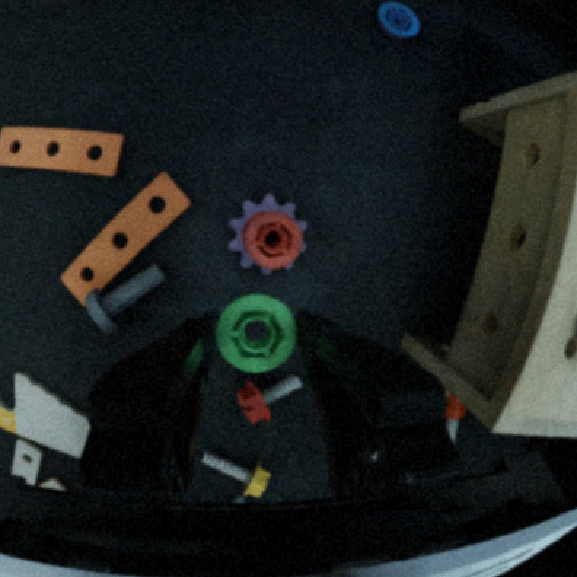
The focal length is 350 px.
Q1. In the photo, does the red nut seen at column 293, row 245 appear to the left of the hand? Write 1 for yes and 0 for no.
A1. 0

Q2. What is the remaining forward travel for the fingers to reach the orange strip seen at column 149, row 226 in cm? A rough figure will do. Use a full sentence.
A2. Along the tool axis, the orange strip seen at column 149, row 226 sits beyond the tool tip by 10cm.

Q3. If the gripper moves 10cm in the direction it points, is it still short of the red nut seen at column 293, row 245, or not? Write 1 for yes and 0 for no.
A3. 0

